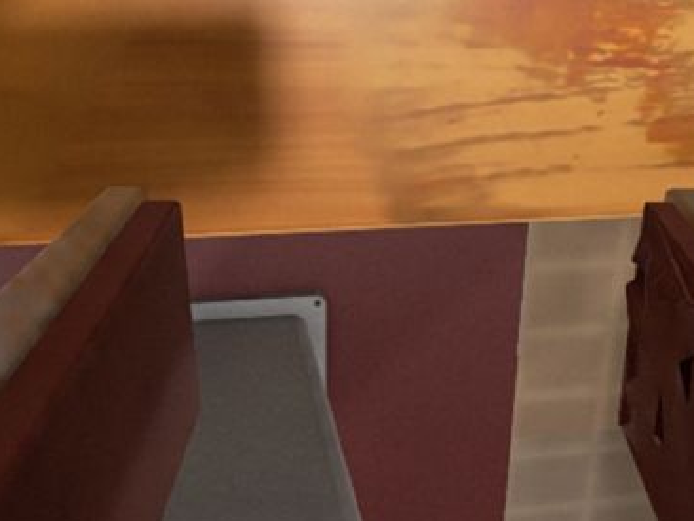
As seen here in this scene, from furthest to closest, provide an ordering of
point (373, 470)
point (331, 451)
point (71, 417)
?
point (373, 470) > point (331, 451) > point (71, 417)

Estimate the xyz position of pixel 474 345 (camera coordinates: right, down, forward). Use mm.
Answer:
(128, 85, 872)

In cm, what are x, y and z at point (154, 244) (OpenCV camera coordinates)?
(-1.4, -0.1, 6.5)

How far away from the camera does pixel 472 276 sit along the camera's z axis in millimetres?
841

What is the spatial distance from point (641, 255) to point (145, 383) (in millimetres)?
40

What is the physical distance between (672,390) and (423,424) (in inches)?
33.59

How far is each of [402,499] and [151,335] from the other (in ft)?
2.969

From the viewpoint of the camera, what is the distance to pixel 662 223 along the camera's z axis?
0.065 meters

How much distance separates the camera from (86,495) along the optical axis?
2.00 inches

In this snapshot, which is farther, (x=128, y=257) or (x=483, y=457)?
(x=483, y=457)

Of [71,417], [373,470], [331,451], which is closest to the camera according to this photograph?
[71,417]

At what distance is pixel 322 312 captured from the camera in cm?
81.6

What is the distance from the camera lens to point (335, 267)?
32.01 inches

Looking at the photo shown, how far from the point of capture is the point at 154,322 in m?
0.065

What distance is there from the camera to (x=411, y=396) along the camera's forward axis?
0.883 meters

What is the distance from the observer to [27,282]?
56 millimetres

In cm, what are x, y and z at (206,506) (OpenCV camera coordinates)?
(-9.0, 15.7, 55.7)

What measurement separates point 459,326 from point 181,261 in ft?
2.626

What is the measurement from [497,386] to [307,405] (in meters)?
0.296

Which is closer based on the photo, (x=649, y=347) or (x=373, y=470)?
(x=649, y=347)

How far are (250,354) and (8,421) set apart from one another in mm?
702

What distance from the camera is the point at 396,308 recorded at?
84.1 cm

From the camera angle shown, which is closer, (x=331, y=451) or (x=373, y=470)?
(x=331, y=451)
